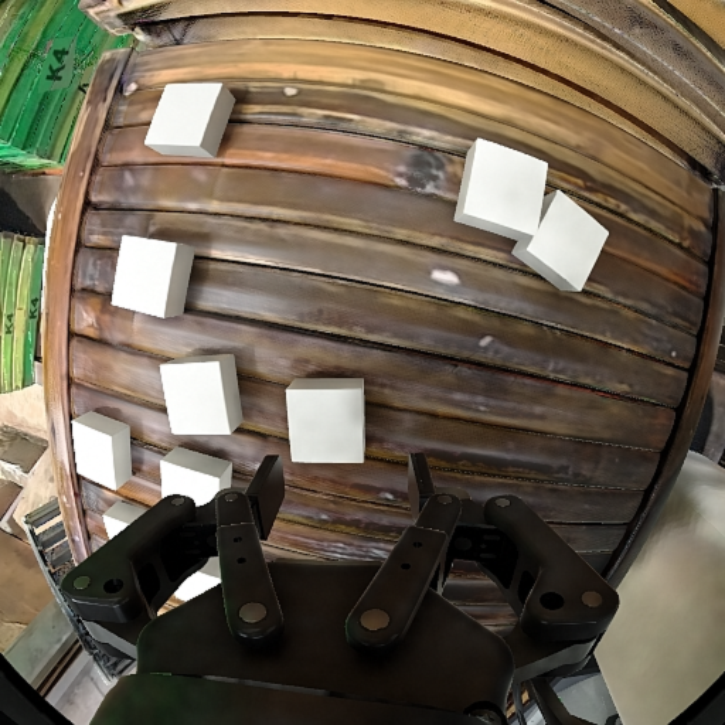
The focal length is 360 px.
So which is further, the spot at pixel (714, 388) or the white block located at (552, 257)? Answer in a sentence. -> Comparing how far the spot at pixel (714, 388) and the white block located at (552, 257) are from the camera, the farther is the spot at pixel (714, 388).
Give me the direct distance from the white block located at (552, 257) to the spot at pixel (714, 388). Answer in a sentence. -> The spot at pixel (714, 388) lies at a distance from the white block located at (552, 257) of about 50.2 centimeters.
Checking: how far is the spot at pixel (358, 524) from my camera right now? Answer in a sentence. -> The camera is separated from the spot at pixel (358, 524) by 25.4 centimeters.
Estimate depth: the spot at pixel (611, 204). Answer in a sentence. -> Relative to the camera, the spot at pixel (611, 204) sits at a depth of 20.3 centimeters.
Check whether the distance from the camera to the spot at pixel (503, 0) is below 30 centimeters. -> yes
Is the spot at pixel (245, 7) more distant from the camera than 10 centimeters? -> yes
